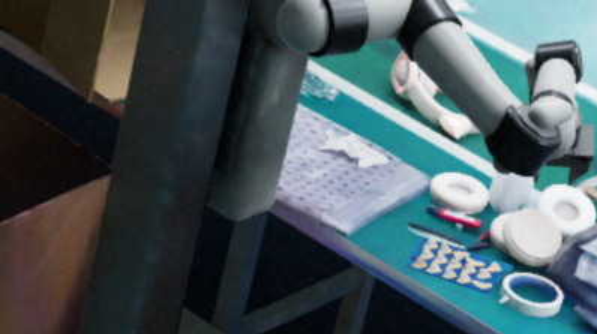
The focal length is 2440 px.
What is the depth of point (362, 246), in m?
3.65
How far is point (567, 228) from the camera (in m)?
3.76
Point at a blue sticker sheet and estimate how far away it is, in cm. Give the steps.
Pixel: (492, 271)
Edges: (414, 250), (501, 279)
Apparent size = √((501 − 414)² + (279 − 250)²) = 92 px
Actual size ≈ 13.9 cm
Depth = focal length × actual size ÷ apparent size = 2440 × 13.9 ÷ 92 = 368.7 cm
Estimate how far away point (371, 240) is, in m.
3.67
